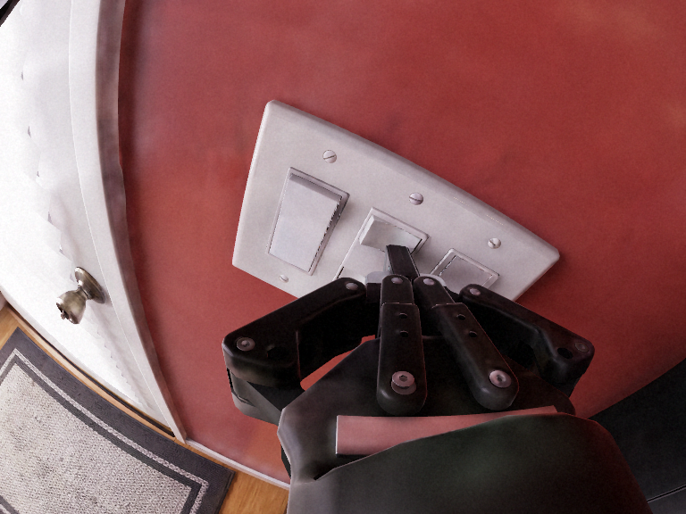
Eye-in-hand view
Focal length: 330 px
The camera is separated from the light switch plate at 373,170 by 14.8cm.
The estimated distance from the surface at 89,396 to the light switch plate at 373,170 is 135.0cm.
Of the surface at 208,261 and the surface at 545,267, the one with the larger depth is the surface at 208,261.
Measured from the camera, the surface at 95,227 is 23.5cm away.
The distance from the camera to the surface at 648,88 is 8.5cm.
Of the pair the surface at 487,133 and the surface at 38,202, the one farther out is the surface at 38,202.
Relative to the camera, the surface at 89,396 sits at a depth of 89.7cm.
